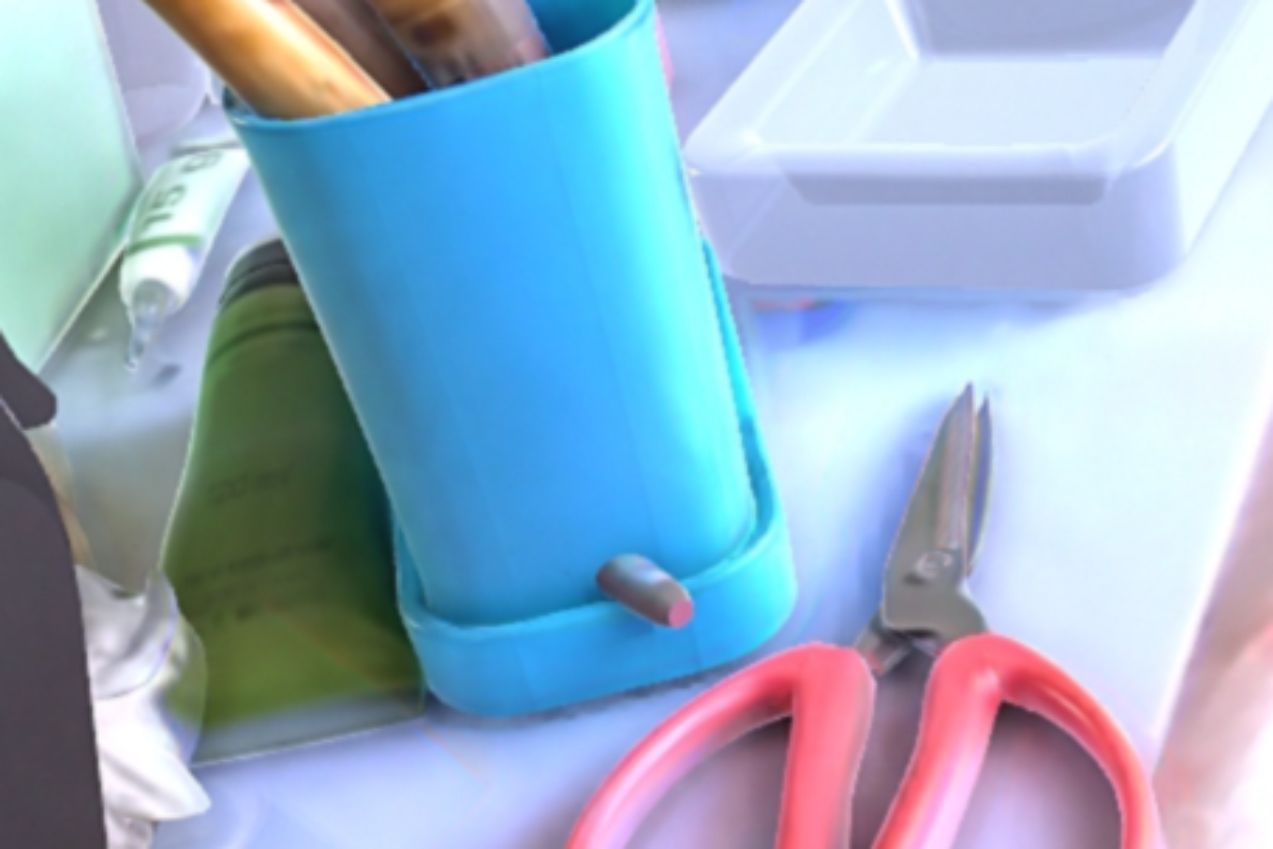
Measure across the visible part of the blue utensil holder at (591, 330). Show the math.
Real span ≈ 7.1 cm
Edges: (311, 303), (693, 211)
Span in pixels = sqrt((693 - 311)^2 + (303 - 211)^2) = 393 px
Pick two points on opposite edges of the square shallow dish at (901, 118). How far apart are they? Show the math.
Real span ≈ 13.2 cm
Edges: (697, 127), (1266, 104)
Span in pixels = sqrt((1266 - 697)^2 + (127 - 104)^2) = 569 px
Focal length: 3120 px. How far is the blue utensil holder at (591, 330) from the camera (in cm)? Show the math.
Depth = focal length * real span / span in pixels = 3120 * 7.1 / 393 = 56.4 cm
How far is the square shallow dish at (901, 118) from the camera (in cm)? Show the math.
Depth = focal length * real span / span in pixels = 3120 * 13.2 / 569 = 72.4 cm
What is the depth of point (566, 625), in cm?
58.4
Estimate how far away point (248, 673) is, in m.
0.611
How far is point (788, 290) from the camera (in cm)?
72.3
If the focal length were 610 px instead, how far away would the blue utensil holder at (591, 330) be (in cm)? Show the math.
Depth = focal length * real span / span in pixels = 610 * 7.1 / 393 = 11.0 cm
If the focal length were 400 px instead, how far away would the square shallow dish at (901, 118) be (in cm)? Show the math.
Depth = focal length * real span / span in pixels = 400 * 13.2 / 569 = 9.3 cm
